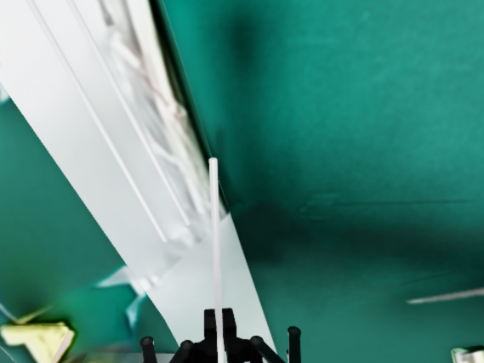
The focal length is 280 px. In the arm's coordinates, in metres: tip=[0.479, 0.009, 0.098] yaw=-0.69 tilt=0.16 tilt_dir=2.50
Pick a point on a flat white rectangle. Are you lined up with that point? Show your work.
Flat white rectangle: at (133, 11)
Going straight down, the gripper lands at: (223, 269)
Gap right in the image ≈ -0.059 m
Gap up in the image ≈ 0.207 m
Image right, in the arm's axes = (cos(yaw), sin(yaw)) = (cos(-0.69), sin(-0.69)) = (0.771, -0.637)
Image up, in the arm's axes = (-sin(yaw), cos(yaw)) = (0.637, 0.771)
Move = gap right · image right + gap up · image up = -0.059 · (0.771, -0.637) + 0.207 · (0.637, 0.771) = (0.086, 0.197) m
Target = tip + move = (0.479, 0.009) + (0.086, 0.197) = (0.565, 0.206) m
Distance to move = √(0.086² + 0.197²) = 0.215 m
Lined up (within 0.02 m)? 0.215 ≥ 0.02, so no
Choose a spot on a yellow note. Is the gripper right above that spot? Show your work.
Yellow note: at (29, 342)
Going straight down, the gripper lands at: (223, 269)
Gap right in the image ≈ -0.195 m
Gap up in the image ≈ -0.082 m
Image right, in the arm's axes = (cos(yaw), sin(yaw)) = (cos(-0.69), sin(-0.69)) = (0.771, -0.637)
Image up, in the arm's axes = (-sin(yaw), cos(yaw)) = (0.637, 0.771)
Move = gap right · image right + gap up · image up = -0.195 · (0.771, -0.637) + (-0.082) · (0.637, 0.771) = (-0.203, 0.061) m
Target = tip + move = (0.479, 0.009) + (-0.203, 0.061) = (0.276, 0.070) m
Distance to move = √((-0.203)² + 0.061²) = 0.212 m
Lined up (within 0.02 m)? 0.212 ≥ 0.02, so no
